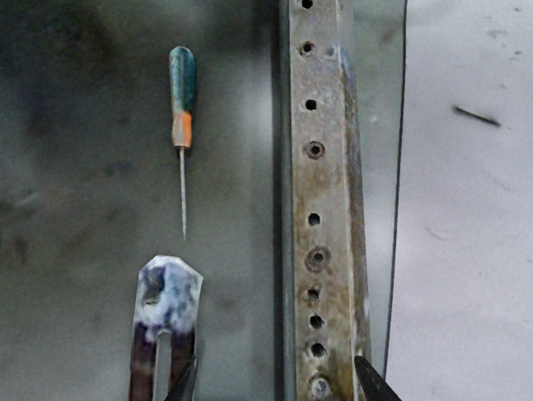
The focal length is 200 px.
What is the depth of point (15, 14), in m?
0.161
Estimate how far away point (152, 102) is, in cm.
15.4
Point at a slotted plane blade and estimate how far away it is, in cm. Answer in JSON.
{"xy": [157, 314], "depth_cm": 12.8}
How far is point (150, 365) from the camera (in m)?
0.131
